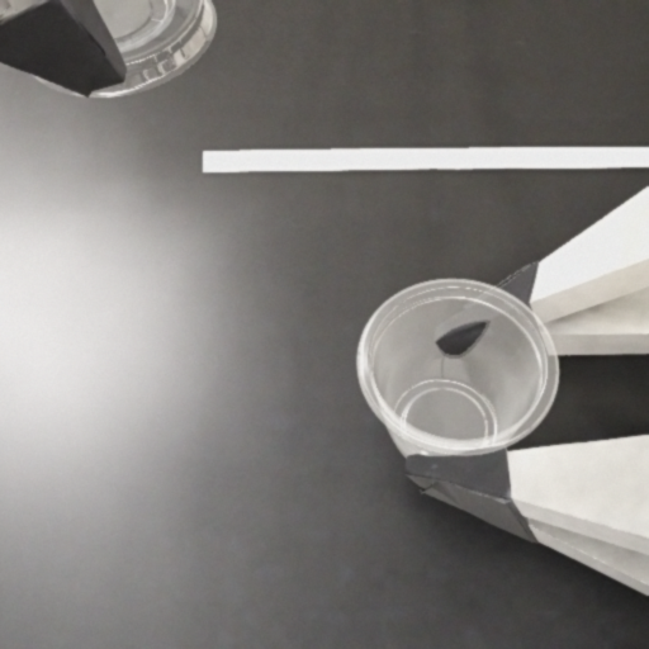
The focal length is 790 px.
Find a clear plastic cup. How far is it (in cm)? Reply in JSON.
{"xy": [399, 387], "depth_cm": 20.3}
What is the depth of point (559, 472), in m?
0.151
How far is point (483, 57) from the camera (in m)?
0.276
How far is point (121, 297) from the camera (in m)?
0.230
